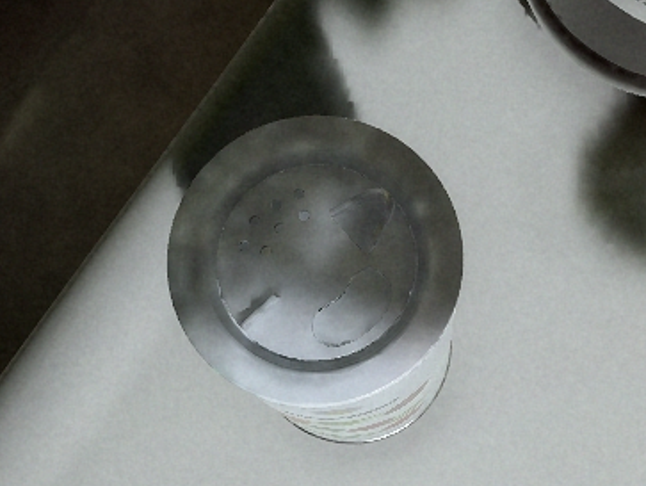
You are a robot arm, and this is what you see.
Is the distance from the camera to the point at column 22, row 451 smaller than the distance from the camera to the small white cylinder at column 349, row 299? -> no
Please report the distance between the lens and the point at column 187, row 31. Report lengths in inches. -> approx. 48.7in
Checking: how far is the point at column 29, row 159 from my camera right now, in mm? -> approx. 1216mm
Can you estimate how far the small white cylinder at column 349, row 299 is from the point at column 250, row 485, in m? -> approx. 0.094m
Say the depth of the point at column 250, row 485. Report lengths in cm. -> approx. 25.4cm
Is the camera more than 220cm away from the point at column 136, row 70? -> no
